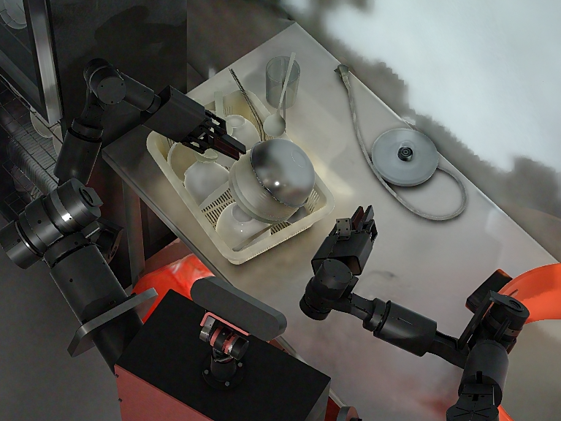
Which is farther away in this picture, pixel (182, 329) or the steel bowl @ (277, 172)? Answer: The steel bowl @ (277, 172)
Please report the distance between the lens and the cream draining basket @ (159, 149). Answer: 311cm
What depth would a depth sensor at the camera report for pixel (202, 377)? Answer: 227cm
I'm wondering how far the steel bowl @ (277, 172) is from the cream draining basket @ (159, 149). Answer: 32cm
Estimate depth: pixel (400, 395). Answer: 290cm
